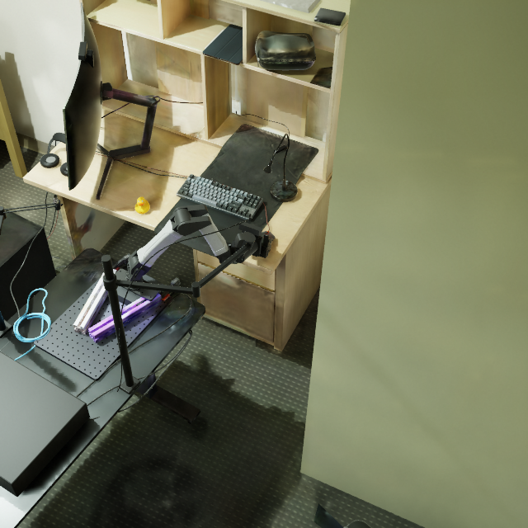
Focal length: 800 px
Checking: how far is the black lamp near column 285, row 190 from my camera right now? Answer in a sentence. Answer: It's roughly 3.48 m from the lens.
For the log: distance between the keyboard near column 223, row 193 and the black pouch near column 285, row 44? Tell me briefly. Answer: 0.67 m or so.
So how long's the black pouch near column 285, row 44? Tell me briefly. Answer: Probably 0.24 m.
